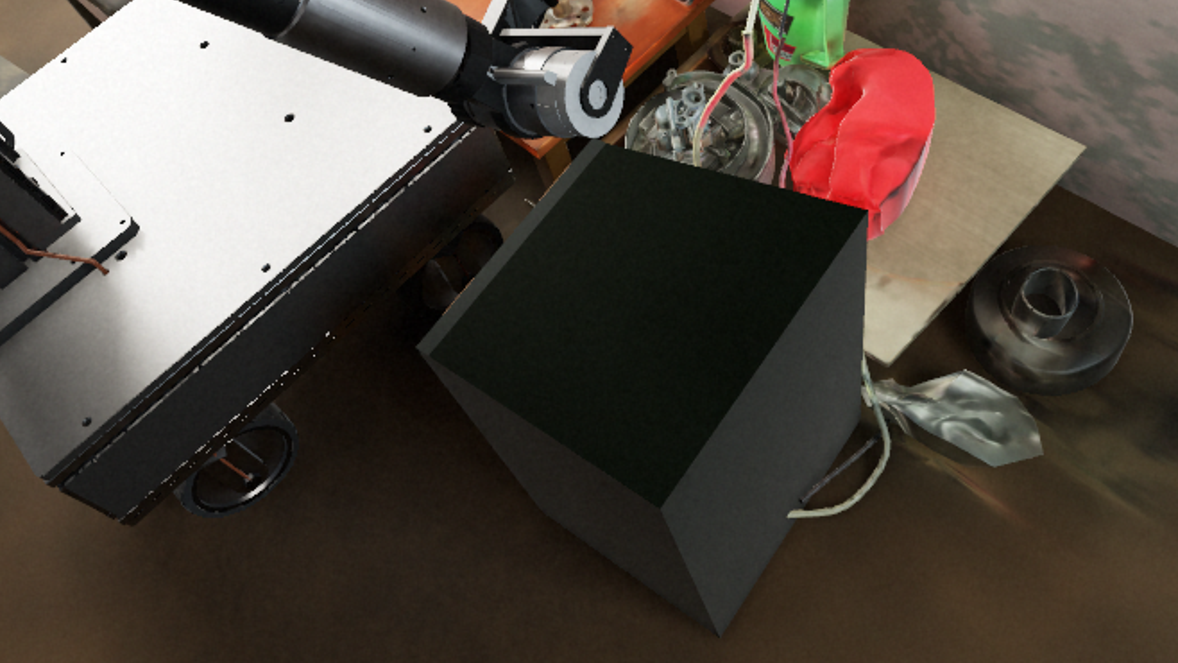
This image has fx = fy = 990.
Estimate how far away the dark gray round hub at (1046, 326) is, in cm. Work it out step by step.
Actual size ≈ 17.6 cm
Opposite edges: (1029, 394), (1066, 247)
Size in the image = sqrt((1066 - 1029)^2 + (394 - 247)^2) = 152 px
Depth = focal length * actual size / size in the image = 990 * 17.6 / 152 = 114.6 cm
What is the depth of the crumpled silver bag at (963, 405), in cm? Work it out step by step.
Actual size ≈ 9.4 cm
Opposite edges: (940, 453), (978, 376)
Size in the image = sqrt((978 - 940)^2 + (453 - 376)^2) = 86 px
Depth = focal length * actual size / size in the image = 990 * 9.4 / 86 = 108.2 cm
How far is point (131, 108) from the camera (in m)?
1.11
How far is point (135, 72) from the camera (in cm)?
114.5
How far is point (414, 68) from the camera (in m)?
0.63
